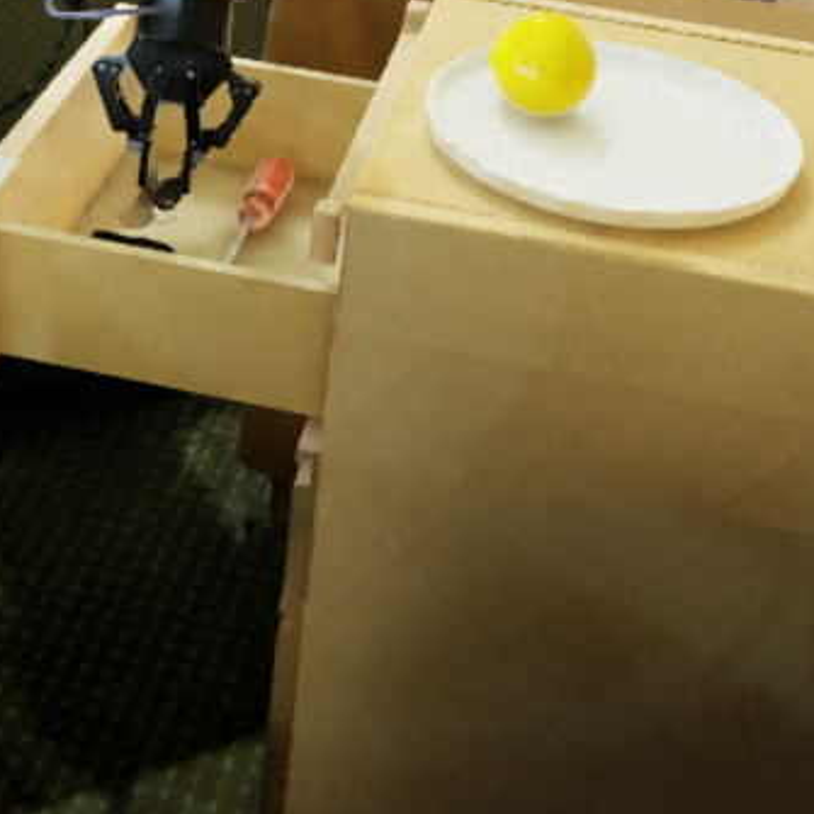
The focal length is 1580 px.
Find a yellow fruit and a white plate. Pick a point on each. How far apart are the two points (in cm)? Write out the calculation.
Yellow fruit: at (552, 78), depth ≈ 110.3 cm
White plate: at (654, 176), depth ≈ 108.7 cm
Difference across the image ≈ 9.8 cm
Depth difference = 110.3 - 108.7 = 1.6 cm
Total distance = √(difference across the image² + depth difference²) = √(9.8² + 1.6²) = 9.9 cm
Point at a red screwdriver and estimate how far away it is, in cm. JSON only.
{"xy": [275, 173], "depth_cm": 137.4}
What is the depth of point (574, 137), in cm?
112.4
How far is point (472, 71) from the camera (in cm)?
118.7
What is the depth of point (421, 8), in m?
1.336
